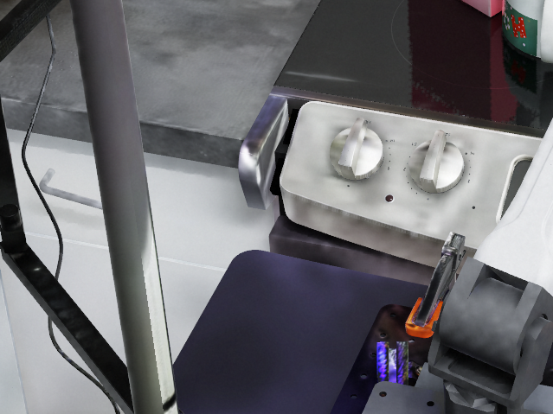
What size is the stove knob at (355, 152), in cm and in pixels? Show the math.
Physical span ≈ 5.2 cm
Opposite edges: (335, 170), (377, 135)
Span in the image = √((377 − 335)² + (170 − 135)²) = 55 px
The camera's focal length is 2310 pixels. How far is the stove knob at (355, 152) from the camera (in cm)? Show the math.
Distance from the camera = focal length × physical span ÷ span in the image = 2310 × 5.2 ÷ 55 = 218.4 cm
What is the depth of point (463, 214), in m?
2.145
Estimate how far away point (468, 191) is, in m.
2.153
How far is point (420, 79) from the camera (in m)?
2.243
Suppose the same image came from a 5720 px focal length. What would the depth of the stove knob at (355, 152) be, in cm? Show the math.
Distance from the camera = focal length × physical span ÷ span in the image = 5720 × 5.2 ÷ 55 = 540.8 cm
